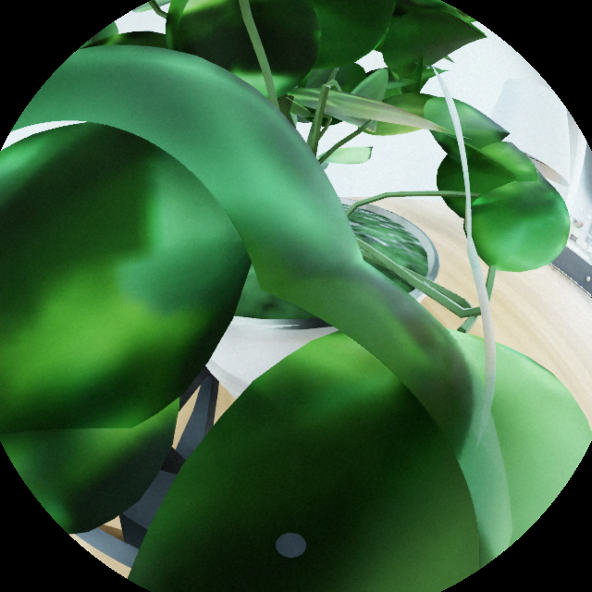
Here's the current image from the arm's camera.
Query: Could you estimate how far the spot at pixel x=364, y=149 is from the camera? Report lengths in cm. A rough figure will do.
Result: 13 centimetres
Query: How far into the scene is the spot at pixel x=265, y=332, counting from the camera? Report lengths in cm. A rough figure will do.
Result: 4 centimetres
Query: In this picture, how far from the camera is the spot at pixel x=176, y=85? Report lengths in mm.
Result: 12 millimetres
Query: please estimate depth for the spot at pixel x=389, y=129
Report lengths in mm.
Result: 95 millimetres
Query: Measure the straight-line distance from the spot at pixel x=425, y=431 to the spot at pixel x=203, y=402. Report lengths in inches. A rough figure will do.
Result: 4 inches
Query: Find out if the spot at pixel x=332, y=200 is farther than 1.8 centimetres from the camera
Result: Yes
